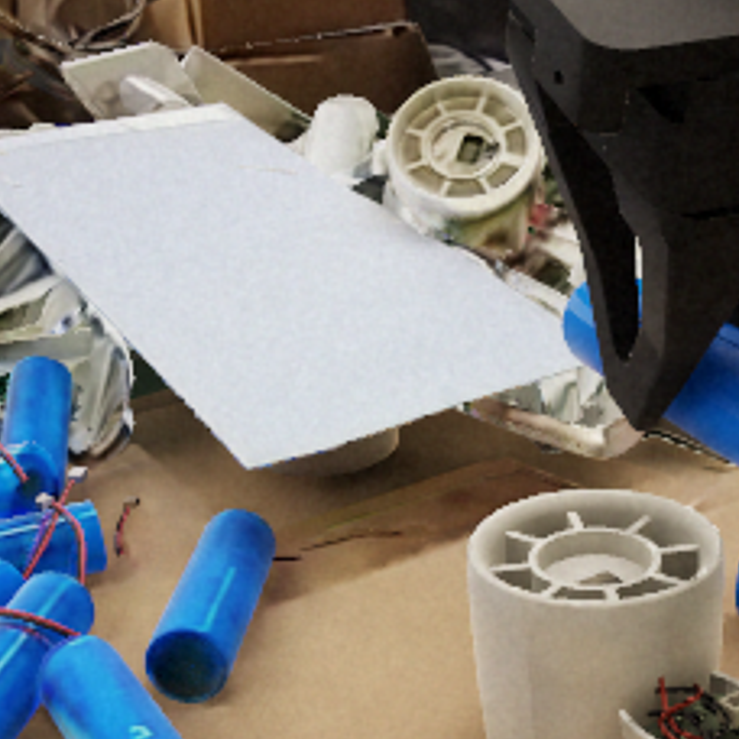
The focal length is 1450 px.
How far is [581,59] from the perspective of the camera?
0.198 meters

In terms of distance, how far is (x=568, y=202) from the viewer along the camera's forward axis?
0.274 meters

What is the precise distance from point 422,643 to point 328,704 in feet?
0.118

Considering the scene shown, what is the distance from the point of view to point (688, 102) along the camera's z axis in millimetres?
203

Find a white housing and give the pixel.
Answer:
[610,701]

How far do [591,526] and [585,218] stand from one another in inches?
3.82

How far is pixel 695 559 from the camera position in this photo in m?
0.320

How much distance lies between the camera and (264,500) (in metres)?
0.476

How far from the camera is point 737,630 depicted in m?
0.377

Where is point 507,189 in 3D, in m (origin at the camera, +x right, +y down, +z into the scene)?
(0.049, -0.063, 0.516)

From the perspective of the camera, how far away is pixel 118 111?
761 millimetres

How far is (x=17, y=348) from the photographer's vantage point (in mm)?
508

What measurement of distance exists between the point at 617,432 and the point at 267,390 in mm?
111

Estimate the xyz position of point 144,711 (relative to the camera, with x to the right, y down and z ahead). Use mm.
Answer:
(-51, 78, 326)
